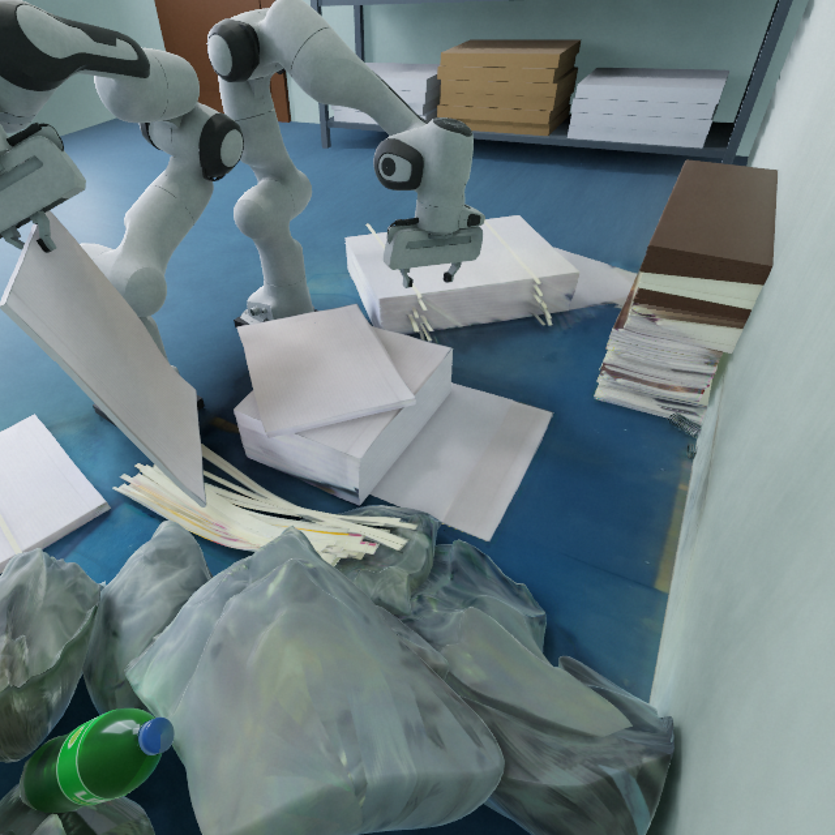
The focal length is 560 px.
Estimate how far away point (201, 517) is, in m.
1.063
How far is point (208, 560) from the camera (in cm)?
100.6
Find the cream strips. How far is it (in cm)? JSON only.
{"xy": [256, 539], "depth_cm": 98.4}
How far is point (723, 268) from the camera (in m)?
0.997
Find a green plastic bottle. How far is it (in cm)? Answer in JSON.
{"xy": [108, 765], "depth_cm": 53.4}
